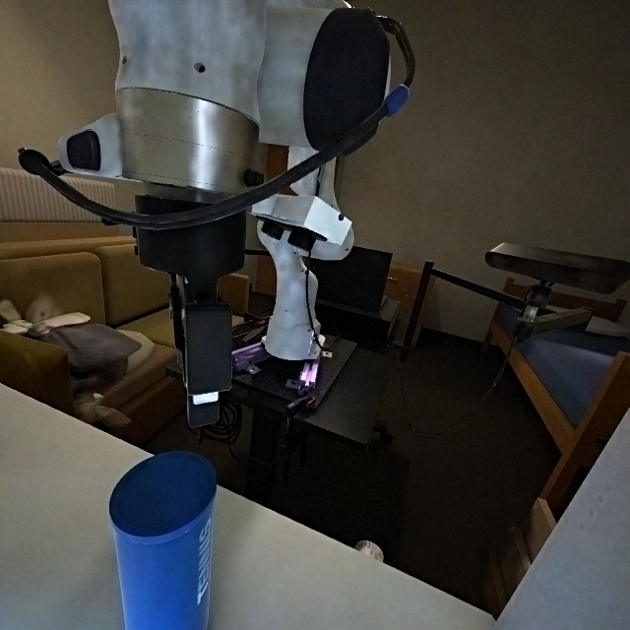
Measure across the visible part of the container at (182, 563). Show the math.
True span ≈ 7.4 cm
Opposite edges: (118, 565), (210, 565)
Span in pixels = 210 - 118 = 92 px
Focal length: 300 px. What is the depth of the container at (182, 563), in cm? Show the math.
Distance from the camera = focal length · true span / span in pixels = 300 · 7.4 / 92 = 24.1 cm
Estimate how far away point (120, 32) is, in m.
0.16
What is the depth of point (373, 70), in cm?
22.0
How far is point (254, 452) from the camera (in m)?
0.92
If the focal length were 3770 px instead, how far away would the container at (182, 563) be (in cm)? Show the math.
Distance from the camera = focal length · true span / span in pixels = 3770 · 7.4 / 92 = 303.2 cm
